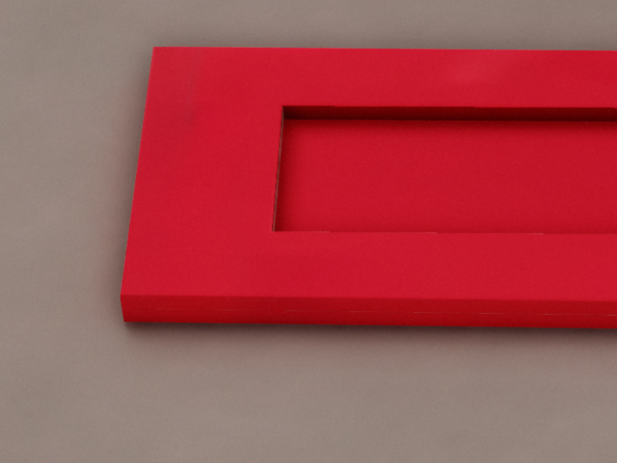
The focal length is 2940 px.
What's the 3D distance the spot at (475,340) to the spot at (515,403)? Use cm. Going straight from the spot at (475,340) to the spot at (515,403) covers 2.8 centimeters.
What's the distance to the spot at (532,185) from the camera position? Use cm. The camera is separated from the spot at (532,185) by 95.2 centimeters.
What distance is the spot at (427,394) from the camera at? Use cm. The depth at the spot at (427,394) is 90.6 centimeters.
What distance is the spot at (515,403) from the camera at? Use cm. The spot at (515,403) appears at a camera distance of 90.2 centimeters.
